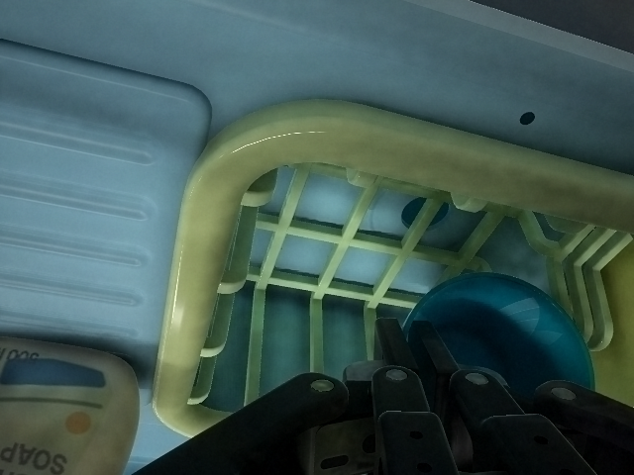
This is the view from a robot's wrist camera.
Range to the yellow-green dish rack located at [387, 149]?
1. 4.6 centimetres 2. 9.4 centimetres 3. 2.2 centimetres

2. 9.4 centimetres

Work out whether point [452, 241] or point [68, 245] is the more distant one.
1. point [68, 245] 2. point [452, 241]

2. point [452, 241]

Report the depth value at point [162, 150].
1. 20.9 centimetres 2. 7.0 centimetres 3. 10.1 centimetres 4. 14.5 centimetres

3. 10.1 centimetres

